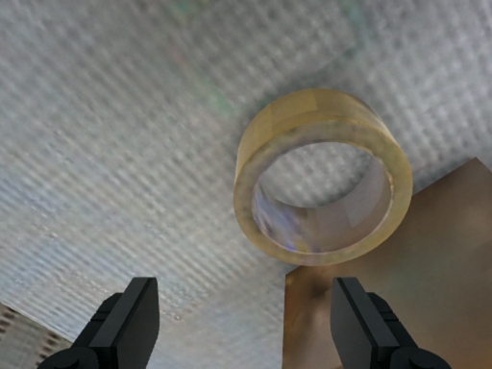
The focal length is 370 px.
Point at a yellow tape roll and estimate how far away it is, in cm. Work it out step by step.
Position in the image: (384, 176)
Edges: (266, 106), (364, 253)
Span in pixels = sqrt((364 - 266)^2 + (253 - 106)^2) = 177 px
Real span: about 10.7 cm
Distance = focal length * real span / span in pixels = 370 * 10.7 / 177 = 22.4 cm
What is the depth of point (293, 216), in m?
0.253
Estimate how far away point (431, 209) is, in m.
0.236
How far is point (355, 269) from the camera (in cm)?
24.8
